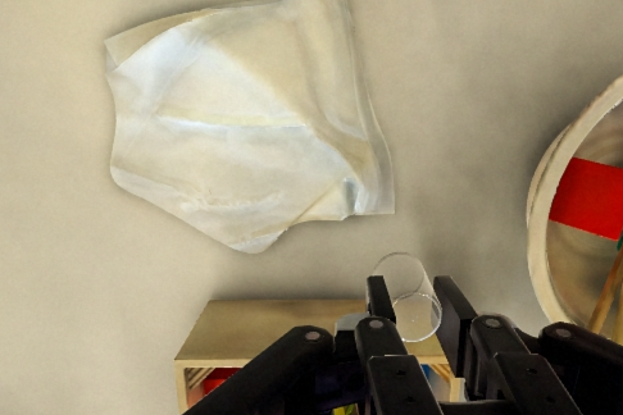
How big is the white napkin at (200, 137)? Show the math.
Actual size ≈ 13.6 cm
Opposite edges: (110, 163), (367, 91)
Apparent size = √((367 − 110)² + (163 − 91)²) = 267 px
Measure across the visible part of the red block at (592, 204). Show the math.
Actual size ≈ 2.8 cm
Opposite edges: (585, 230), (605, 165)
Apparent size = √((605 − 585)² + (230 − 165)²) = 68 px
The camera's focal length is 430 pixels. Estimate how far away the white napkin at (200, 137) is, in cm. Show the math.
Depth = focal length × actual size ÷ apparent size = 430 × 13.6 ÷ 267 = 21.9 cm
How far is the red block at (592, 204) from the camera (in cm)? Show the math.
Depth = focal length × actual size ÷ apparent size = 430 × 2.8 ÷ 68 = 17.7 cm
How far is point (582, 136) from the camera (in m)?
0.175
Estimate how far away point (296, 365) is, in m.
0.105
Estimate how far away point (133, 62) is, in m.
0.200
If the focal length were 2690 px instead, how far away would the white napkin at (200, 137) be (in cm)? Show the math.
Depth = focal length × actual size ÷ apparent size = 2690 × 13.6 ÷ 267 = 137.0 cm
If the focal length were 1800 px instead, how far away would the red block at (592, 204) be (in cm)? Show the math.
Depth = focal length × actual size ÷ apparent size = 1800 × 2.8 ÷ 68 = 74.1 cm
